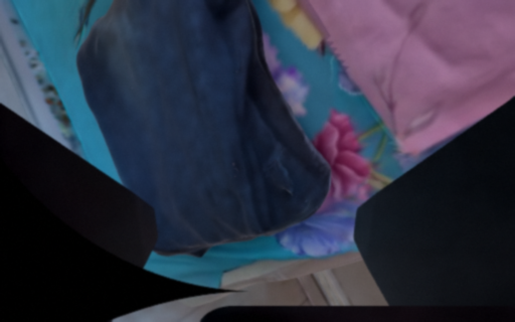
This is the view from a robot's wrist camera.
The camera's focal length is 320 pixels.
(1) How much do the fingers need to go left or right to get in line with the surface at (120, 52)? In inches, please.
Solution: left 5.4 inches
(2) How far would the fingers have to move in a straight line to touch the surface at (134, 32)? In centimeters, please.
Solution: 26.8 centimeters
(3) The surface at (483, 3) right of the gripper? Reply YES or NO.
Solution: YES
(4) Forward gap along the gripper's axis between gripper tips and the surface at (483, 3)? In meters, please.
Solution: 0.083 meters
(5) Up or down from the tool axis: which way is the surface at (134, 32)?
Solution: up
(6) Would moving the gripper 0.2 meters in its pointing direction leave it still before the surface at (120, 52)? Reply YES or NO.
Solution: YES
